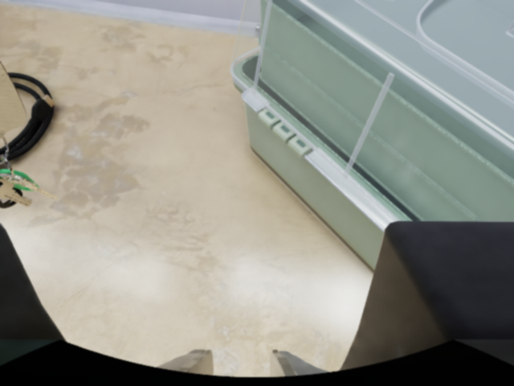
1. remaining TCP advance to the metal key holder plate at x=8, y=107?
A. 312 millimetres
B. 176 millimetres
B
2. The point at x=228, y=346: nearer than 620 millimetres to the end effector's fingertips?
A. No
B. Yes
B
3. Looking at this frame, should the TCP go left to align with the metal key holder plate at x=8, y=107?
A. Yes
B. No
A
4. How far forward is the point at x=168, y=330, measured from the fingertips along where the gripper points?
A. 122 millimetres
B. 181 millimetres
B
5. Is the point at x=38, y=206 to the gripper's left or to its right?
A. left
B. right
A
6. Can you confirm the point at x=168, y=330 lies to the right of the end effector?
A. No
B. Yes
A
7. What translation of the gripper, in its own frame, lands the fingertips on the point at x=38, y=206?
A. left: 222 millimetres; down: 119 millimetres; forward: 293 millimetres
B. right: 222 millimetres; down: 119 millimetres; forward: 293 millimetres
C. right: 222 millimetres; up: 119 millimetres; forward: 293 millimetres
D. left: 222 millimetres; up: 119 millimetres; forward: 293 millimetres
A
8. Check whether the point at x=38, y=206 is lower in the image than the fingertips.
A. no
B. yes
A
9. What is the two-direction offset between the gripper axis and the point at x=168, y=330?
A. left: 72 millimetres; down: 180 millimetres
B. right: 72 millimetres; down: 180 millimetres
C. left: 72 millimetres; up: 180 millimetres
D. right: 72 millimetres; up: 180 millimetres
A
